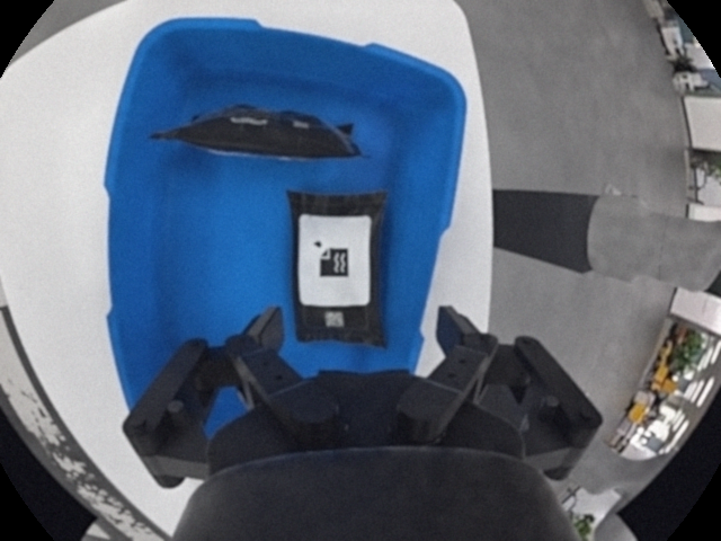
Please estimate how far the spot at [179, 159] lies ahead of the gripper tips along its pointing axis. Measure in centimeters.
Estimated 6.1 centimeters.
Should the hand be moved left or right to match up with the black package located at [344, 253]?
Hmm, left.
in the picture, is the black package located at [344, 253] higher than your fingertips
Yes.
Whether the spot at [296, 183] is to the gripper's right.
No
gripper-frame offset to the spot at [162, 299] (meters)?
The gripper should go 0.173 meters left, 0.010 meters down and 0.050 meters forward.
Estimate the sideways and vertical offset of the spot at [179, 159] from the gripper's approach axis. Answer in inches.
The in-plane displacement from the gripper axis to the spot at [179, 159] amounts to 5.8 inches left and 4.2 inches up.
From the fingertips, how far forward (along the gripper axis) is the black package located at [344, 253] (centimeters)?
Something like 6.6 centimeters.
